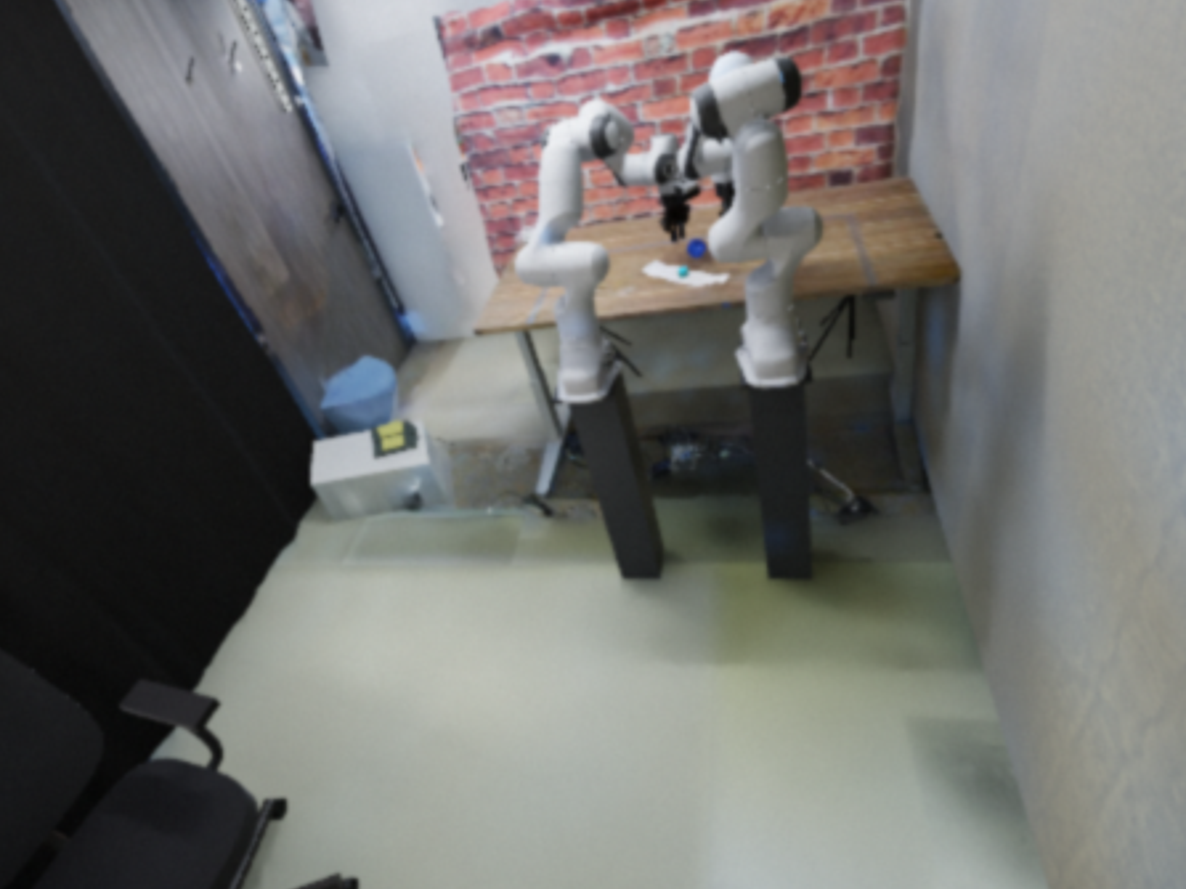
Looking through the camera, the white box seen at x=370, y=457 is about 2.93 metres away.
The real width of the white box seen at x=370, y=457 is 0.39 metres.
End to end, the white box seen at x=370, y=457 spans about 0.56 metres.
